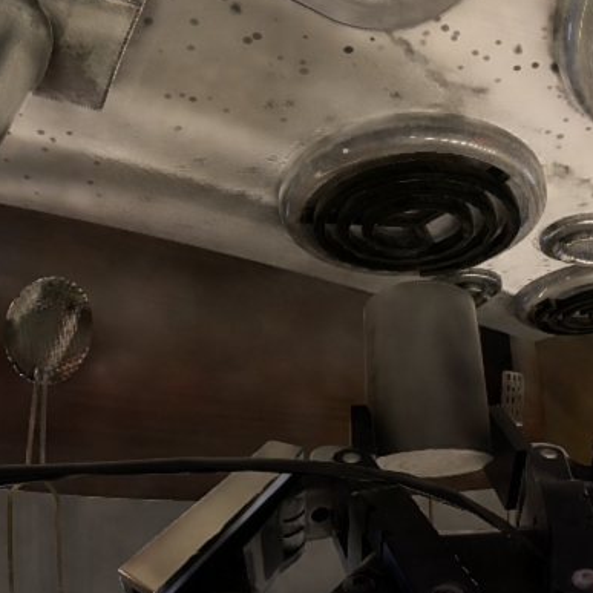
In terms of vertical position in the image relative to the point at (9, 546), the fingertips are further up.
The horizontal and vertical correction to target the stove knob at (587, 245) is 11.1 cm to the right and 6.2 cm up.
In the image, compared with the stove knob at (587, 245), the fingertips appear lower.
